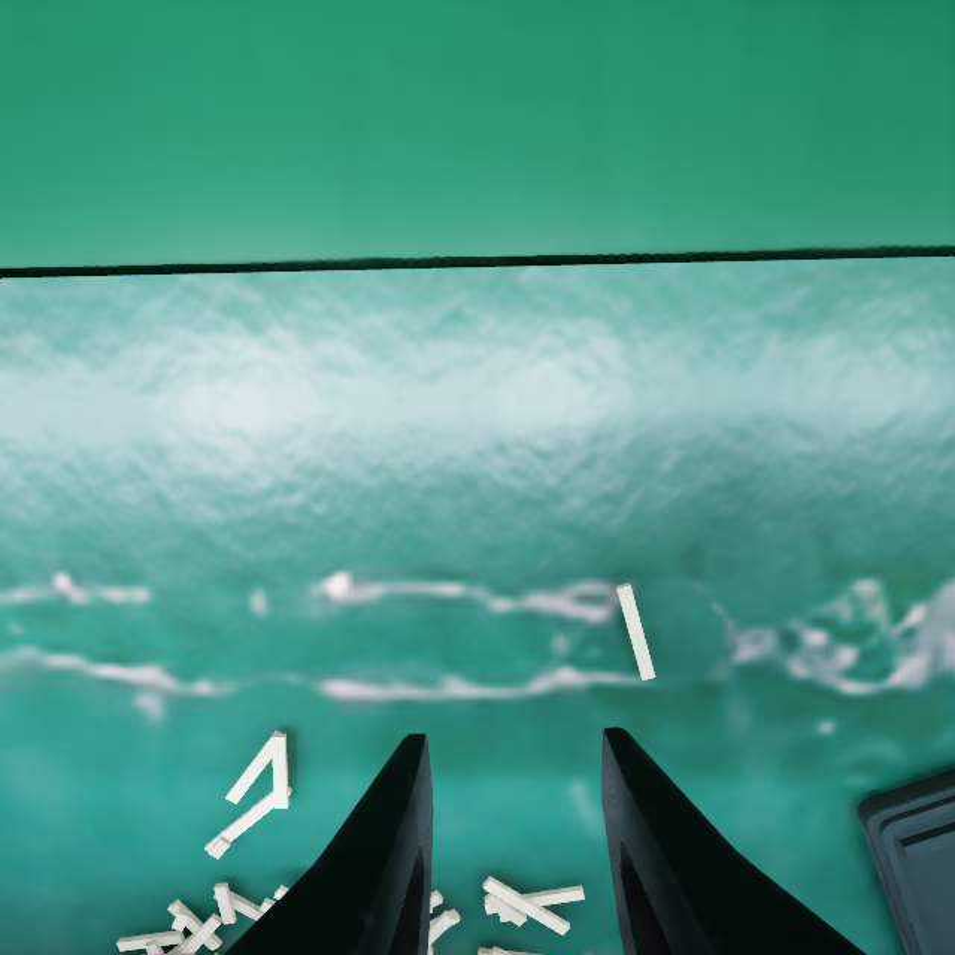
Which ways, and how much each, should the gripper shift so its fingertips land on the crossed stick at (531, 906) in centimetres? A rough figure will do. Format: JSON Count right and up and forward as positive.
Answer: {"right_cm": 1, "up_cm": -8, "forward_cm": 3}
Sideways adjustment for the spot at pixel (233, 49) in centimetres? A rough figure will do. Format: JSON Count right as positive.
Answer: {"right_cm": -5}
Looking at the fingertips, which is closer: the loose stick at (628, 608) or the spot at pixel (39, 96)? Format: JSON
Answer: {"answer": "loose stick at (628, 608)"}
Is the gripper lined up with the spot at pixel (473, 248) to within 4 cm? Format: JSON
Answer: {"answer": false}
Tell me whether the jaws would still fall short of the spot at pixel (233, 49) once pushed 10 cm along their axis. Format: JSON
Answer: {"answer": false}
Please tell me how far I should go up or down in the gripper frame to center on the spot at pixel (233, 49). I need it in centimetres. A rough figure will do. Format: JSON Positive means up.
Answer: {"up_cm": 10}
